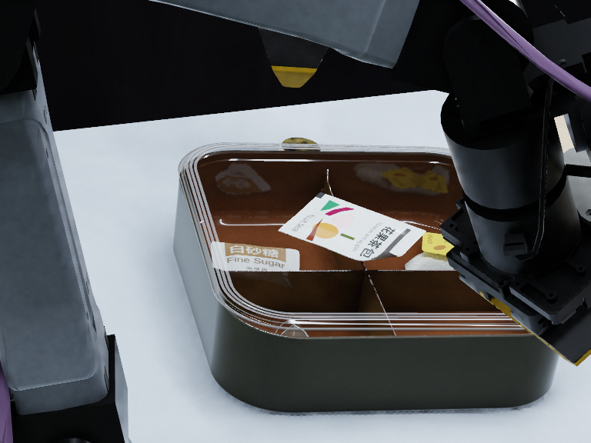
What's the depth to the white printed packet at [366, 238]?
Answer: Looks like 1.46 m.
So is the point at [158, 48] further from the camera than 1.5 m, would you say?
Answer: yes
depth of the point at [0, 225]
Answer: The camera is 1.05 m from the point at [0, 225].
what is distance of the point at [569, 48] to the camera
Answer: Estimated at 1.04 m.
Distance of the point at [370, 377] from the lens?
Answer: Approximately 1.39 m.
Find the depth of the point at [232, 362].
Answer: 1.39 m.
